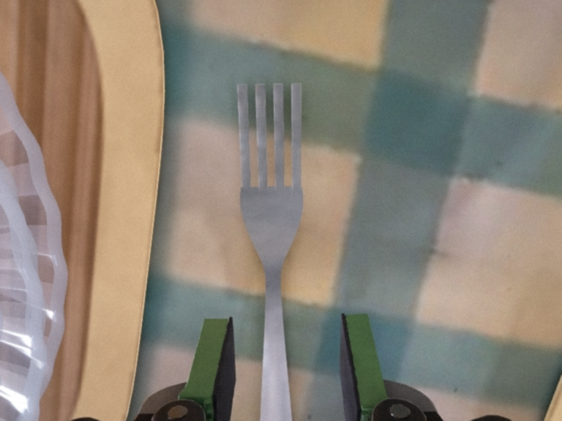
Operator: dist pixel column 272, row 370 to the silver fork located at column 269, row 229?
1. 0.118 meters
2. 0.537 meters
3. 0.252 meters
4. 0.055 meters
Robot: 4.
Operator: dist pixel column 82, row 284 to pixel column 130, row 220?
1. 0.046 meters
2. 0.032 meters
3. 0.021 meters
Robot: 2.
Operator: dist pixel column 283, row 173 to pixel column 268, row 318?
1. 0.053 meters
2. 0.011 meters
3. 0.005 meters
4. 0.024 meters
Robot: 1.
